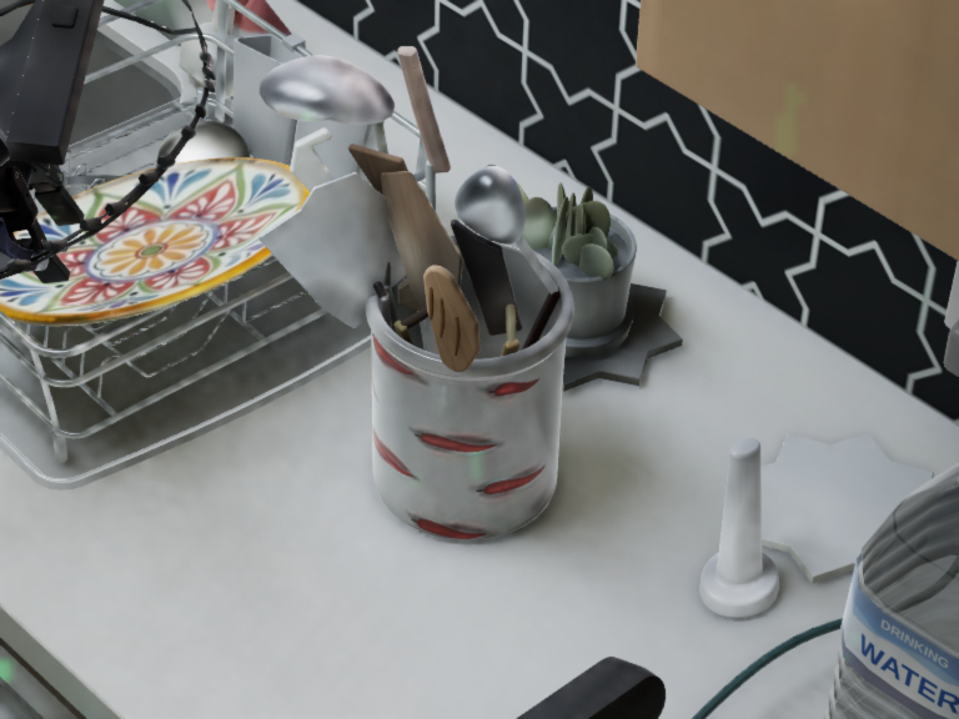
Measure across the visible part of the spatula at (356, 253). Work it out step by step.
Actual span ≈ 7.3 cm
Opposite edges: (311, 296), (389, 224)
Span in pixels = √((389 − 311)² + (296 − 224)²) = 106 px
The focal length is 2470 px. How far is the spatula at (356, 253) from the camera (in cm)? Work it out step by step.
Distance = focal length × actual span ÷ span in pixels = 2470 × 7.3 ÷ 106 = 170.1 cm
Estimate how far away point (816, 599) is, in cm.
175.0
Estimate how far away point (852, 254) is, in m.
1.890
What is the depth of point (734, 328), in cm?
196.9
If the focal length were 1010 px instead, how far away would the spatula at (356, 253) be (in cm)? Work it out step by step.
Distance = focal length × actual span ÷ span in pixels = 1010 × 7.3 ÷ 106 = 69.6 cm
